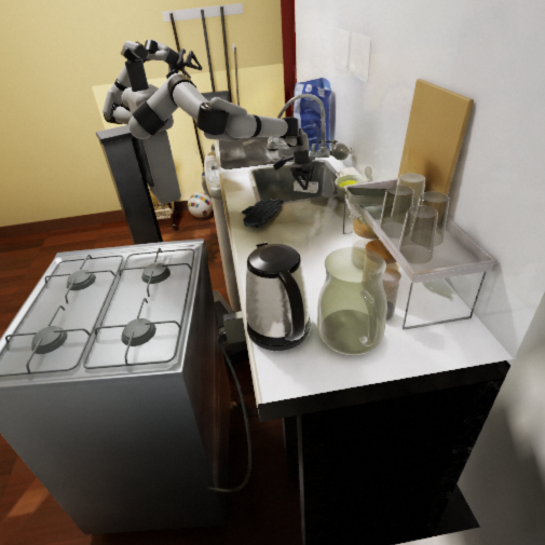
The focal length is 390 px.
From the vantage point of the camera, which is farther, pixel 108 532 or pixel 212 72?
pixel 212 72

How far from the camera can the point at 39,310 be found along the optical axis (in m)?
1.11

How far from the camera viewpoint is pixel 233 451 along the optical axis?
1.68 metres

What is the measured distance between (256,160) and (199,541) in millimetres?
1558

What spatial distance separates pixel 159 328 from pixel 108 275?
1.088 ft

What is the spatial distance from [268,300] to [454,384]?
0.45 meters

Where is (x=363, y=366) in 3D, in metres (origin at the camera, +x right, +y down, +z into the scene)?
(0.191, 0.199, 0.841)

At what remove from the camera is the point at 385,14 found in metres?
1.13

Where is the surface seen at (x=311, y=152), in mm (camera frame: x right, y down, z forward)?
(154, -483, 1571)

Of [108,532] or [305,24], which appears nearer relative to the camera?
[108,532]

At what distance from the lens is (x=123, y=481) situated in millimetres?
1176

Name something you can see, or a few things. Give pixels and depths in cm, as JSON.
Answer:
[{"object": "wooden chopping board", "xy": [444, 123], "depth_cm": 91.2}, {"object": "upturned drinking glass", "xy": [416, 232], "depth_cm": 84.0}, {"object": "clear greenish pitcher", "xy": [342, 296], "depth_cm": 77.1}, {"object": "pinkish-grey rack", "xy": [465, 261], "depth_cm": 87.5}, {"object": "steel gas stove", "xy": [111, 318], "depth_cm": 106.6}]

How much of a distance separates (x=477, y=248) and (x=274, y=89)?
2.56 m

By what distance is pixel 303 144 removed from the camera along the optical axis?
4.392 feet

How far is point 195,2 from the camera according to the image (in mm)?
2583

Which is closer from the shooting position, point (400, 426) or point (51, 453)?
point (400, 426)

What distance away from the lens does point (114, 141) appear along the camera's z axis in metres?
1.35

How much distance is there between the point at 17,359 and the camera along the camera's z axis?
3.175 feet
